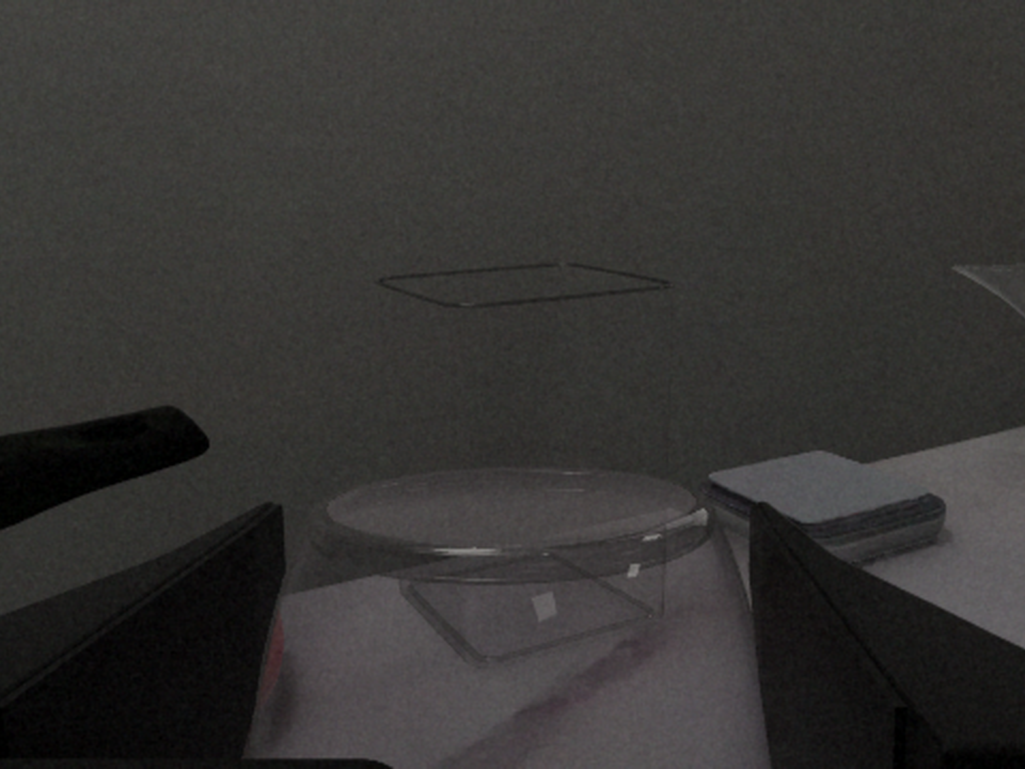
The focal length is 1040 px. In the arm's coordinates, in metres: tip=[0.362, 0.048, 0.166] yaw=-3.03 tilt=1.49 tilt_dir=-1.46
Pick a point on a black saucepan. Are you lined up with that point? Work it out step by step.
Black saucepan: pixel (67, 468)
Where the gripper would land if lowered straight down: below the picture
Error right in the picture ≈ -0.125 m
Error up in the picture ≈ 0.104 m
Picture right, in the arm's axes = (cos(yaw), sin(yaw)) = (cos(-3.03), sin(-3.03)) = (-0.994, -0.111)
Picture up, in the arm's axes = (-sin(yaw), cos(yaw)) = (0.111, -0.994)
Move = error right · picture right + error up · picture up = -0.125 · (-0.994, -0.111) + 0.104 · (0.111, -0.994) = (0.136, -0.090) m
Target = tip + move = (0.362, 0.048) + (0.136, -0.090) = (0.498, -0.042) m
Distance to move = √(0.136² + (-0.090)²) = 0.163 m
Lined up (within 0.02 m)? 0.163 ≥ 0.02, so no
